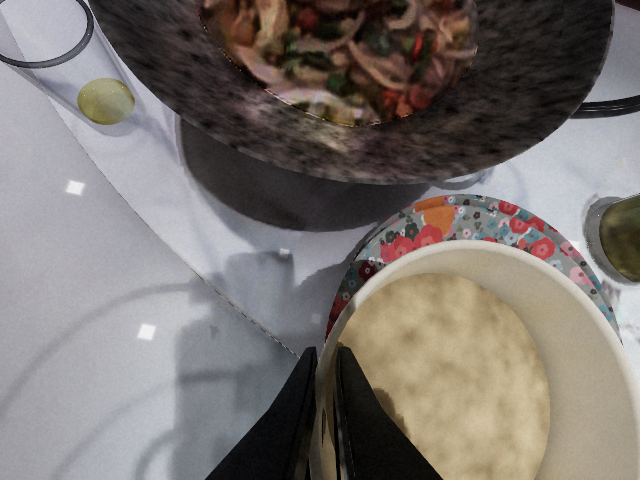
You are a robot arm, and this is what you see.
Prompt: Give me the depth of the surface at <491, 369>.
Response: Estimated at 10.4 centimetres.

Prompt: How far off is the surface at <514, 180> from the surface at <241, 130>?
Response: Roughly 24.6 centimetres.

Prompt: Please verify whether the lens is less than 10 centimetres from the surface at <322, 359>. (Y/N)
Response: Y

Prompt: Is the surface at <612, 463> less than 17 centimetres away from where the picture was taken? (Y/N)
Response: Y

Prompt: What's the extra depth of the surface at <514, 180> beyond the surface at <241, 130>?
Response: That's about 13.4 centimetres.

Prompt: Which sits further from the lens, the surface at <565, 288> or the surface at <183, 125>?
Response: That's the surface at <183, 125>.

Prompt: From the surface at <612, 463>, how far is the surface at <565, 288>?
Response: About 5.7 centimetres, straight-line.

